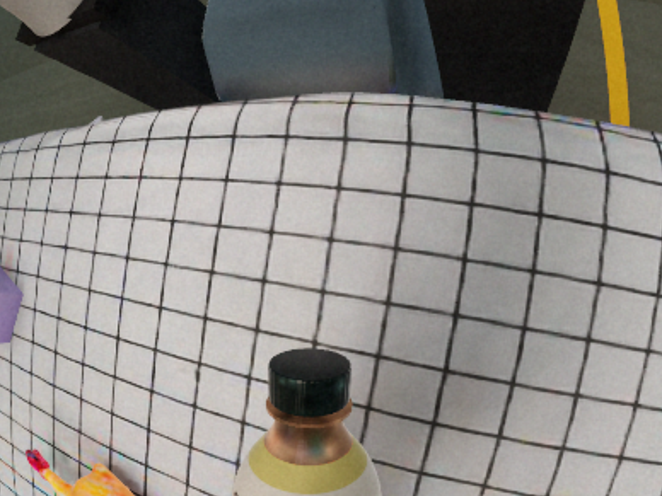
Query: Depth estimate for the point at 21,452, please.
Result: ~16.2 inches
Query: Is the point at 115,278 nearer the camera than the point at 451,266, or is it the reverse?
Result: the point at 451,266
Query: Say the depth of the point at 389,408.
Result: ~11.5 inches
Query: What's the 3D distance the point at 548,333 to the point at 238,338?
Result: ~8.9 inches
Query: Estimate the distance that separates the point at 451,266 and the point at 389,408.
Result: ~4.2 inches
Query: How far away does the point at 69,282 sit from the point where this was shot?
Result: ~15.7 inches
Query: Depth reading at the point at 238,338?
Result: ~13.1 inches
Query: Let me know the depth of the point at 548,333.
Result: ~10.4 inches
